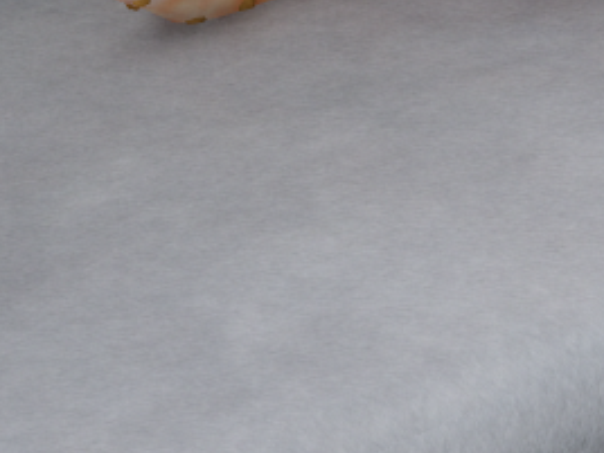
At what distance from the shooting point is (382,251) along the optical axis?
1.063m

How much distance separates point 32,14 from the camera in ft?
4.651

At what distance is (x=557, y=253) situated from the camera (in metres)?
1.045

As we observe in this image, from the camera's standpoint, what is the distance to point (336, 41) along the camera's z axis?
129.8cm

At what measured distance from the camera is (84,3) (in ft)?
4.668

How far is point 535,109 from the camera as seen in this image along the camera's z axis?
1.181 metres

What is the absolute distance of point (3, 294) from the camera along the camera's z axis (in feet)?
3.550

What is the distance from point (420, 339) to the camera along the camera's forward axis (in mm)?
990

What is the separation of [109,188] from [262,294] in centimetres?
14.4

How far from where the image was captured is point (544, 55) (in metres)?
1.238

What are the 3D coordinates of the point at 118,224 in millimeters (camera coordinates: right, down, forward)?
(-57, -1, 1133)

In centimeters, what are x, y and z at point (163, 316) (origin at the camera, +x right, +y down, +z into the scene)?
(-4.0, 2.6, 103.7)

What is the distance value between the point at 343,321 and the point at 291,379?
0.149 ft

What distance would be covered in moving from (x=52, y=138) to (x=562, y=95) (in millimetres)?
180

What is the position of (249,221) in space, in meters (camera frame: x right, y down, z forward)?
(-0.016, -0.001, 1.110)
